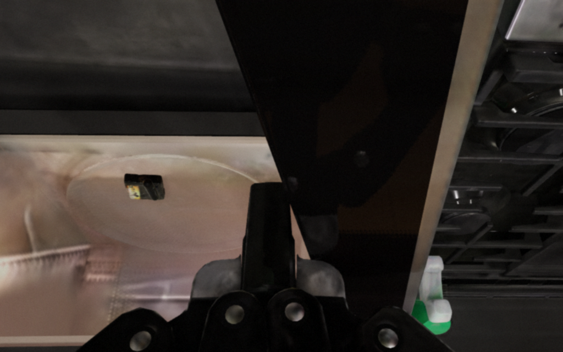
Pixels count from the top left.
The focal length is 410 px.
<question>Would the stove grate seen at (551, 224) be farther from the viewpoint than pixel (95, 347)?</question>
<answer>yes</answer>
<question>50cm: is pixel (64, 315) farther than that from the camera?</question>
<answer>yes</answer>
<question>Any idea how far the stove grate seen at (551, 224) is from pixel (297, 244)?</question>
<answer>39.2cm</answer>
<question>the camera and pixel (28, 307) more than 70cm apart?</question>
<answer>no</answer>
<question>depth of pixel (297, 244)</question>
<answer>73.1cm</answer>
